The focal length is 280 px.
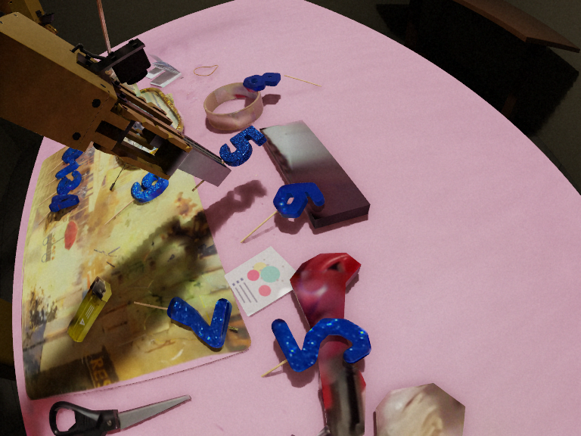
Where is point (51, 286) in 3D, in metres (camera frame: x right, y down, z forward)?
(-0.317, 0.091, 0.270)

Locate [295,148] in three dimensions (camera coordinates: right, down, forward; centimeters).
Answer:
(0.6, -8.1, 32.3)

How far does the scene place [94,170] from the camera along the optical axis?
0.375 m

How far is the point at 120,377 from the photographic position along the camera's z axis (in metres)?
0.212

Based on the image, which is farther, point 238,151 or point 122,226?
point 122,226

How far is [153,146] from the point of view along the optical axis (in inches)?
8.63

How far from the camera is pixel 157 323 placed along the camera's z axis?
242 millimetres

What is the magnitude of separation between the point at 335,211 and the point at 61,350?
354 millimetres

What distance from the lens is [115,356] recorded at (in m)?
0.224

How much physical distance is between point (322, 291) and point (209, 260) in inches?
4.71

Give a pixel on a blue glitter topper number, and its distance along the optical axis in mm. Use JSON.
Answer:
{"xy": [355, 334], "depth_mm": 199}

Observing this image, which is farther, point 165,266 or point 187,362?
point 165,266

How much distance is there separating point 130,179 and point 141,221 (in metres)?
0.084

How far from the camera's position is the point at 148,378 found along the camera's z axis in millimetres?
213

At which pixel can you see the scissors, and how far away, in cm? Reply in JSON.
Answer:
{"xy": [88, 424], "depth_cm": 17.7}

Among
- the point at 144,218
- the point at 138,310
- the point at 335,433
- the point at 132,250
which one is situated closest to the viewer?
the point at 335,433

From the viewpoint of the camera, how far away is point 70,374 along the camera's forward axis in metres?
0.211

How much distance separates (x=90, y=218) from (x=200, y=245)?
0.190 metres

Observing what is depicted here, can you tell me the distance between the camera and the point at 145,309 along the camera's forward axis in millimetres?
250
